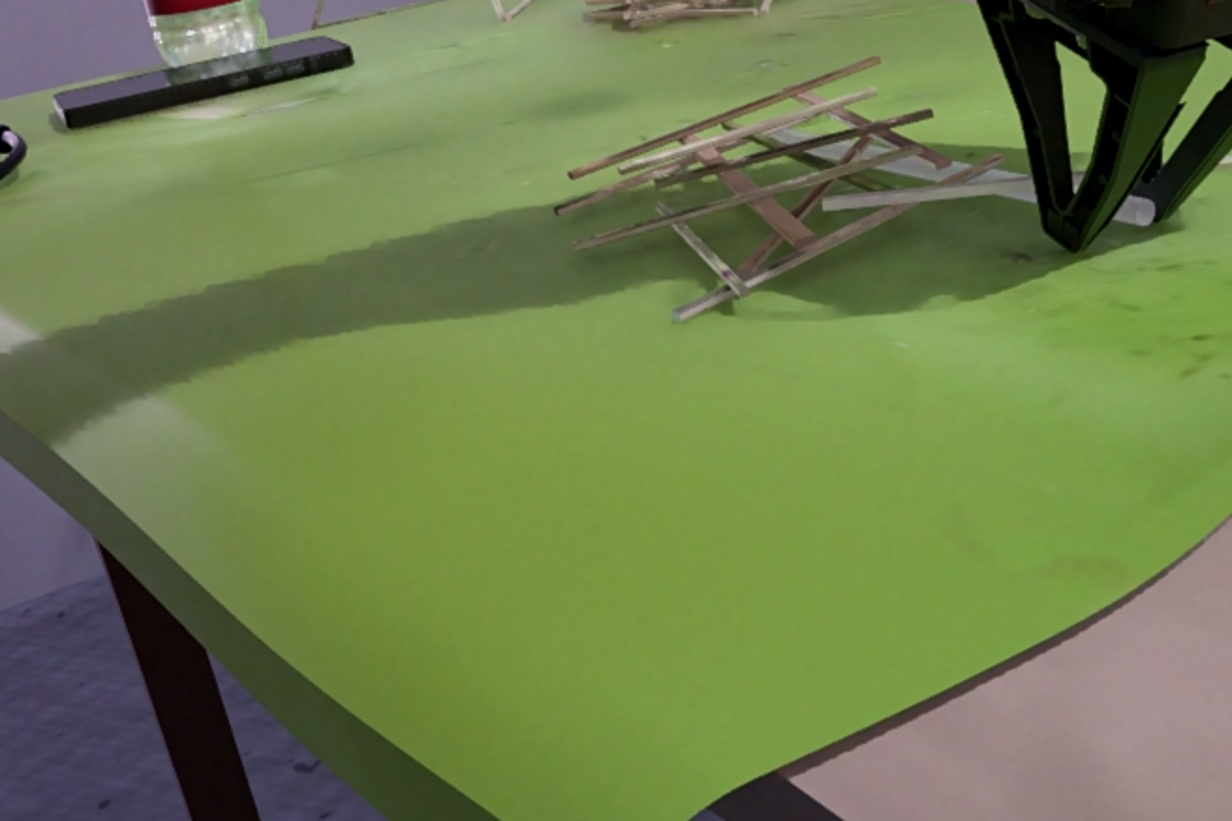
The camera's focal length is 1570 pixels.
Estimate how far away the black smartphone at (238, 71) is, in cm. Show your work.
True span ≈ 16.3 cm
Opposite edges: (58, 112), (351, 47)
Span in pixels = √((351 − 58)² + (112 − 47)²) = 300 px
Distance from the camera = focal length × true span / span in pixels = 1570 × 16.3 / 300 = 85.3 cm
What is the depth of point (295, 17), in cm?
210.3
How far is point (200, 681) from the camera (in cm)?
111.1
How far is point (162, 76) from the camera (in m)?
0.916
